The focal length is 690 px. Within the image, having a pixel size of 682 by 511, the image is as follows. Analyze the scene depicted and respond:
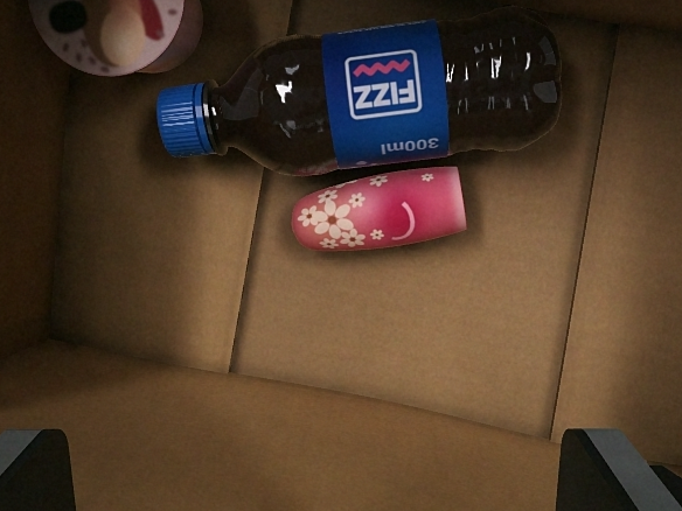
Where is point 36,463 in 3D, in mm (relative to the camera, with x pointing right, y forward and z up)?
(-39, 90, -27)

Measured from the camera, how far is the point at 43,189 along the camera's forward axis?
1.039ft

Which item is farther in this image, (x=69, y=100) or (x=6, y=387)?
(x=69, y=100)

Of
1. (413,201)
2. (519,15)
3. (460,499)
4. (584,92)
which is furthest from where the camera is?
(584,92)

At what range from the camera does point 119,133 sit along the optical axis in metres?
0.328

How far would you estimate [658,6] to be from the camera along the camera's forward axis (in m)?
0.276

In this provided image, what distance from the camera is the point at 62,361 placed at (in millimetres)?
315

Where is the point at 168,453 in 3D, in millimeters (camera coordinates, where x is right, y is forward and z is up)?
(-58, 232, -66)

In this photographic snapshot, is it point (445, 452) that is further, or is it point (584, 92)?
point (584, 92)

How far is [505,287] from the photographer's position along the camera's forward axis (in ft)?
1.079

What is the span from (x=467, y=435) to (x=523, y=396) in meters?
0.041

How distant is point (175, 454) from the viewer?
0.762 feet

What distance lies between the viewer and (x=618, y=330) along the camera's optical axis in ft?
1.064

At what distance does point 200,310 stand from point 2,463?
0.253 meters

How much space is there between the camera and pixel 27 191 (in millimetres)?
302

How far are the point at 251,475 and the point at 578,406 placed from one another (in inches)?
7.00

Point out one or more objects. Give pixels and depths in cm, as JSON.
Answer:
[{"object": "small pink flowered container", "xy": [395, 212], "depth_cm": 29.4}, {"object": "cola bottle", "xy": [394, 69], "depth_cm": 26.3}]

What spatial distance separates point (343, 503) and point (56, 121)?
216mm
